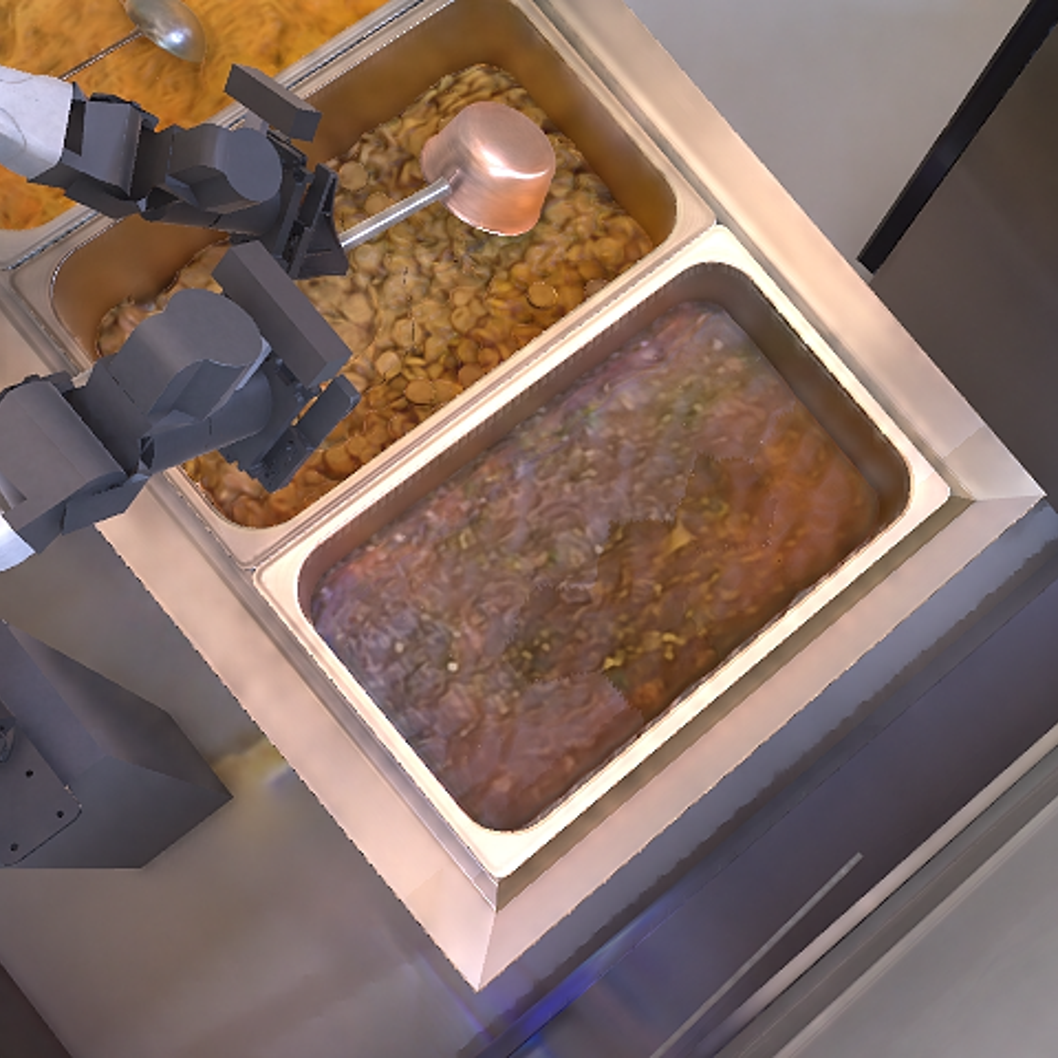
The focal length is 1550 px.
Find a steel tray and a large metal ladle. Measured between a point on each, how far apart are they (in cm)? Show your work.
Steel tray: at (389, 494), depth ≈ 133.1 cm
Large metal ladle: at (497, 157), depth ≈ 141.5 cm
Gap in the image plane ≈ 32.0 cm
Depth gap = 141.5 − 133.1 = 8.4 cm
Total distance = √(gap in the image plane² + depth gap²) = √(32.0² + 8.4²) = 33.1 cm
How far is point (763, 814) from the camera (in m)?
2.018
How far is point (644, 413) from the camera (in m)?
1.479
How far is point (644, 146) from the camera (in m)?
1.428
